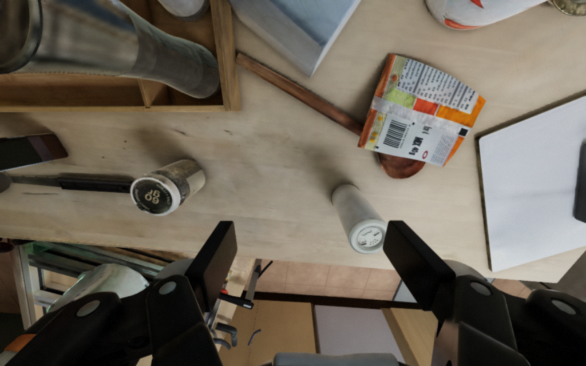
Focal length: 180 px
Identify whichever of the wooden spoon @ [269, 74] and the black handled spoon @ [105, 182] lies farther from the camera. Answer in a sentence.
That would be the black handled spoon.

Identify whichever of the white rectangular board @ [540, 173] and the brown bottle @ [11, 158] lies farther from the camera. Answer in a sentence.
That would be the white rectangular board.

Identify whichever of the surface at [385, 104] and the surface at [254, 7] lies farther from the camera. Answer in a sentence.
That would be the surface at [385, 104].

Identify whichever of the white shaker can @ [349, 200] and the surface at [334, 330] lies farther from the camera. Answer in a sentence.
That would be the surface at [334, 330].

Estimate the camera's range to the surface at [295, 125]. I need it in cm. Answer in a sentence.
I'd estimate 27.3 cm.

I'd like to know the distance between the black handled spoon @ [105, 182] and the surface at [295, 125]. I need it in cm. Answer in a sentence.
The distance is about 31.7 cm.

